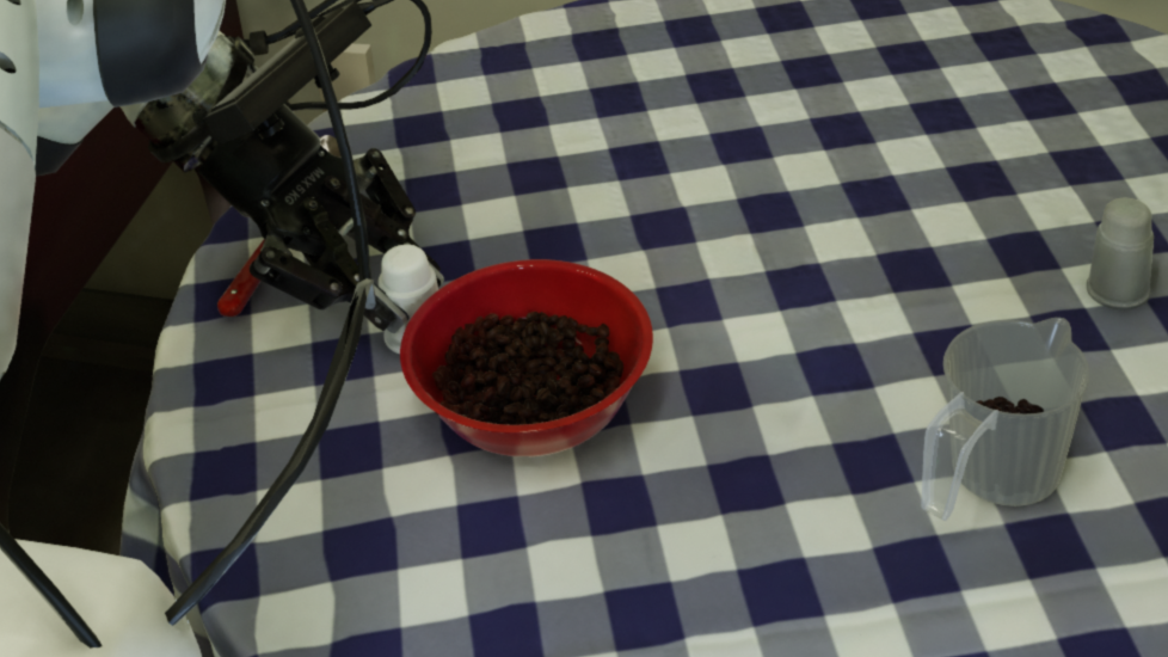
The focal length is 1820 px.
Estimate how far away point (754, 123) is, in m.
1.450
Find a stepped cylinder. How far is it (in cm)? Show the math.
Position in the image: (1130, 245)
Edges: (1117, 309), (1123, 198)
Span in pixels = sqrt((1123 - 1117)^2 + (309 - 198)^2) = 111 px
Physical span: about 7.7 cm
Depth = focal length * physical span / span in pixels = 1820 * 7.7 / 111 = 126.3 cm
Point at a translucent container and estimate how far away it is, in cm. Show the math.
Position in the image: (1039, 448)
Edges: (984, 499), (1027, 322)
Span in pixels = sqrt((1027 - 984)^2 + (499 - 322)^2) = 182 px
Physical span: about 10.9 cm
Depth = focal length * physical span / span in pixels = 1820 * 10.9 / 182 = 109.0 cm
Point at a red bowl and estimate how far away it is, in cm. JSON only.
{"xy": [438, 317], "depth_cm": 121.7}
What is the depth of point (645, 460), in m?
1.156
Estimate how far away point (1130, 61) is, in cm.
148.2
